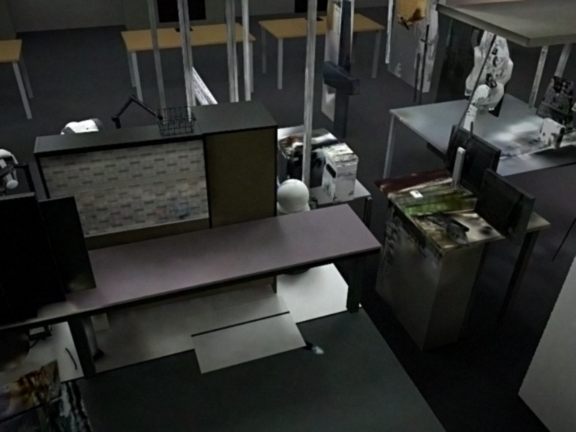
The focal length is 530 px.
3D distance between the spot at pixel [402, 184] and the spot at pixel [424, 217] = 42 cm
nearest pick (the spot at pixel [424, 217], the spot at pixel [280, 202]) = the spot at pixel [280, 202]
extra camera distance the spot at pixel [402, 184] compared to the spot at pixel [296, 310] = 104 cm
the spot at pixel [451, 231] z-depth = 300 cm
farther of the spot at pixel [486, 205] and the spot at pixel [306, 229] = the spot at pixel [486, 205]
